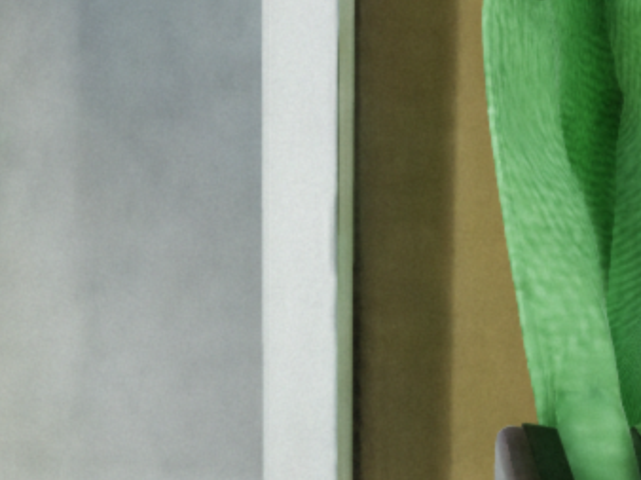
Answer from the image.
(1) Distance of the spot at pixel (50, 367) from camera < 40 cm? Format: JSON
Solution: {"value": false}
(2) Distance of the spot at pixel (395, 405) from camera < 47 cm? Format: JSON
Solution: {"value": true}
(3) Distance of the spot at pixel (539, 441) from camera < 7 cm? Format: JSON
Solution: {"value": false}
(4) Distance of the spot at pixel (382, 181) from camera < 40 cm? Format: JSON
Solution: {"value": true}
